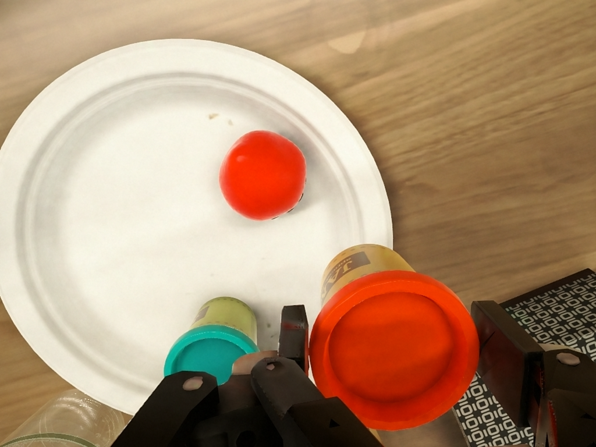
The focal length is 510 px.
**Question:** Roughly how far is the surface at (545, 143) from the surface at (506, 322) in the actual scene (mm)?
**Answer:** 174

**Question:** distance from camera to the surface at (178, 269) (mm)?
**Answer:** 301

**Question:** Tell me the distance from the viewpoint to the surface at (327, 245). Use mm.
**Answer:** 298

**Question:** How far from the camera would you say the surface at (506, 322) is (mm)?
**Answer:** 147

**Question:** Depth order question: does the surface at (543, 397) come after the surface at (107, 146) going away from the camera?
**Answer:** no

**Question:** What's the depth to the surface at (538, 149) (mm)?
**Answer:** 285

